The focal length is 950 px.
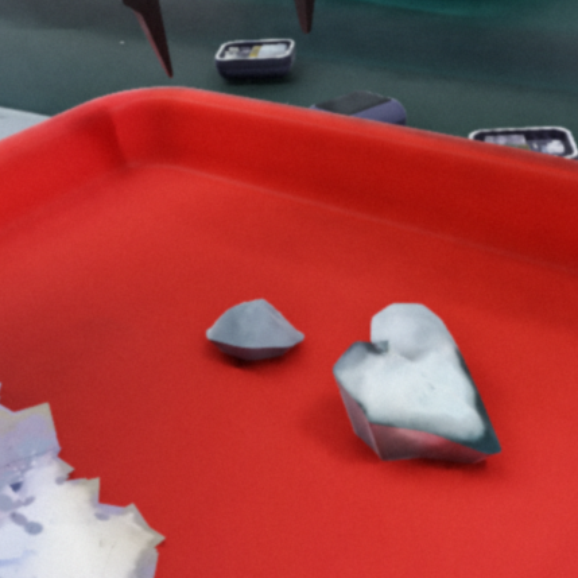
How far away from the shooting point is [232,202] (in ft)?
1.275

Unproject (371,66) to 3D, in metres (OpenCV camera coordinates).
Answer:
(0.049, -0.130, 0.570)

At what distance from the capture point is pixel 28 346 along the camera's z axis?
313mm

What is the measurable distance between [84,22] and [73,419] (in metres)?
0.510

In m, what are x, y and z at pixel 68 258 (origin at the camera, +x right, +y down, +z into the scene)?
(-0.084, -0.011, 0.364)

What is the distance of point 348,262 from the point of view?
13.29 inches

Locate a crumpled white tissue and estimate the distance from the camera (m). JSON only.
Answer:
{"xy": [406, 360], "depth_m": 0.251}

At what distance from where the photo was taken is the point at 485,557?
21.4 cm

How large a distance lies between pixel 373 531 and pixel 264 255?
0.477 feet

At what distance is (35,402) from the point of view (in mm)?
286

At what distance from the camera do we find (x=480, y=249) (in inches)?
13.13

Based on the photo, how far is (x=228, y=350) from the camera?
0.951 ft

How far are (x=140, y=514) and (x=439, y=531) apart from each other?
0.076 metres

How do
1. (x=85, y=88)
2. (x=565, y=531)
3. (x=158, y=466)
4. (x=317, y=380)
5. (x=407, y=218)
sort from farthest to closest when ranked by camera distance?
(x=85, y=88) → (x=407, y=218) → (x=317, y=380) → (x=158, y=466) → (x=565, y=531)

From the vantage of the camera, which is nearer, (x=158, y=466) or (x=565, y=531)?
(x=565, y=531)

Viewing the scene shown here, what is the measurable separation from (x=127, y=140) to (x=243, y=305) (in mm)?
157

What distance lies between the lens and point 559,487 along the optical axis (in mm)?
230

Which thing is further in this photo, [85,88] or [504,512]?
[85,88]
